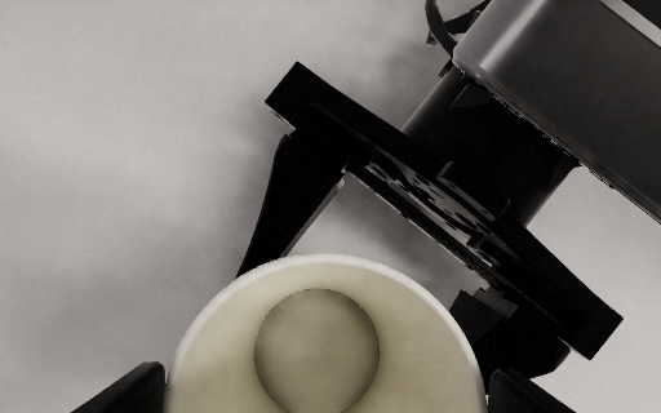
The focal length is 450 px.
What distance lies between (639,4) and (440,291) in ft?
0.489

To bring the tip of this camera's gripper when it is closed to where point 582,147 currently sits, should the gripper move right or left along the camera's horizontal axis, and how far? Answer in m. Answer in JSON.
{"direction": "right", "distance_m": 0.047}

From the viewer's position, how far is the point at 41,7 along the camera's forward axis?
0.209m

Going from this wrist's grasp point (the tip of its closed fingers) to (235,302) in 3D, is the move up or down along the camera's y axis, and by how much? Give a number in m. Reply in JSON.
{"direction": "up", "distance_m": 0.021}

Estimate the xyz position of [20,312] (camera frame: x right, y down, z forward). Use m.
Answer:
(-0.132, 0.045, 0.192)

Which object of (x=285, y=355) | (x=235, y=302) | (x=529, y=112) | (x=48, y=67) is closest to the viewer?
(x=529, y=112)

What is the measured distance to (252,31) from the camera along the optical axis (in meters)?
0.215

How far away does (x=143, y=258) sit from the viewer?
199 mm

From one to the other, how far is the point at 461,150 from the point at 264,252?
0.237 feet

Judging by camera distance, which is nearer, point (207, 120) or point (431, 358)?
point (431, 358)

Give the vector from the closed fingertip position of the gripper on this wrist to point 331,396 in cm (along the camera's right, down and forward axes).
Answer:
(0.1, 2.9, 6.8)

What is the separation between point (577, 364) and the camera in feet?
0.680

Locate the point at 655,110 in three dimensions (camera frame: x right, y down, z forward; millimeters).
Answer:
(56, -17, 78)

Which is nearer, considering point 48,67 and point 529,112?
point 529,112

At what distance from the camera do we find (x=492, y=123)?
14.0 cm

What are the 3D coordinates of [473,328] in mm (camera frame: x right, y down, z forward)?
(49, 42, 155)

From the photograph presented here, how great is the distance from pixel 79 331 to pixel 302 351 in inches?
3.82

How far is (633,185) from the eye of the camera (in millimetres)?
82

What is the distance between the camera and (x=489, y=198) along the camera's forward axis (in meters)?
0.128

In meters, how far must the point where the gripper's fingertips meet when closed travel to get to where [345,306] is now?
0.073

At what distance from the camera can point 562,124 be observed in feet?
0.270

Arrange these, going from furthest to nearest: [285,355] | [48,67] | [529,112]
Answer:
[48,67] > [285,355] > [529,112]

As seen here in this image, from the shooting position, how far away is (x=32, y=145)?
20.1cm

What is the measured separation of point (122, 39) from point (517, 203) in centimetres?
18.6

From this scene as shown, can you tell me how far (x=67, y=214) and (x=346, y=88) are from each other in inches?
5.42

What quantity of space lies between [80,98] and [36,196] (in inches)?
1.88

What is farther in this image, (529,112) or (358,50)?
(358,50)
